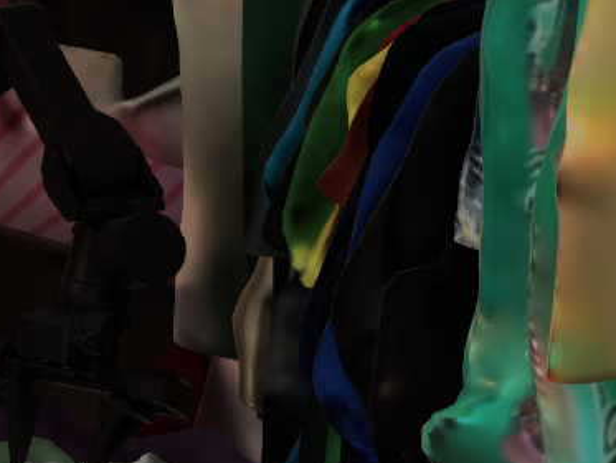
Which is farther away in this picture, the surface at column 572, row 295 or the surface at column 175, row 323? Answer: The surface at column 175, row 323.
Of the surface at column 458, row 382 and the surface at column 197, row 424, which has the smaller depth? Answer: The surface at column 458, row 382.
Can you tell how far the surface at column 165, row 227 is from the camera? Answer: 3.78 meters.
Tell me the distance from the viewpoint to the surface at column 524, row 55. Answer: 3.39 meters.
What's the camera depth reading for the surface at column 101, row 184? Answer: 3.84 meters.
Distance, the surface at column 524, row 55 to the surface at column 572, row 295? Answer: 0.21 meters.
